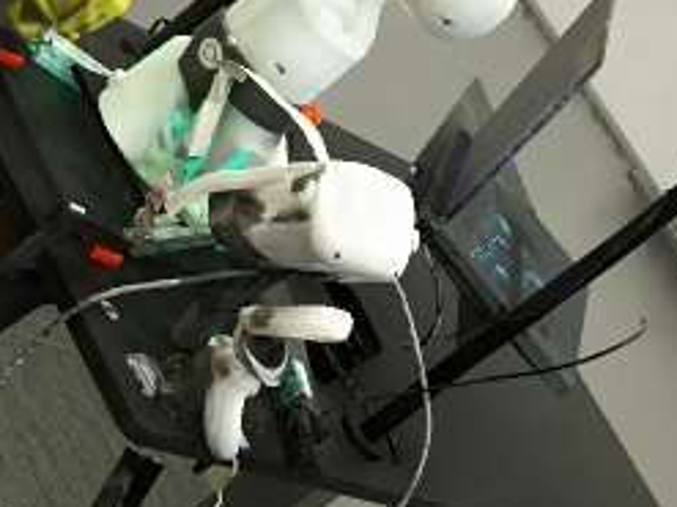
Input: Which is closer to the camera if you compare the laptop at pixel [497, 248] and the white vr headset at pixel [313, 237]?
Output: the white vr headset
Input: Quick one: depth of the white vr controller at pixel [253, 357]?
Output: 1.98 m
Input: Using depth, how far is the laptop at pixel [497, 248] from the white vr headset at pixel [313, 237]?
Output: 0.46 m
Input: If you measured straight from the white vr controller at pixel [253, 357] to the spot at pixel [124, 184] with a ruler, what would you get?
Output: 0.27 m
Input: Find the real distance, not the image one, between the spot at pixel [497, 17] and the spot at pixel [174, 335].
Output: 0.39 m
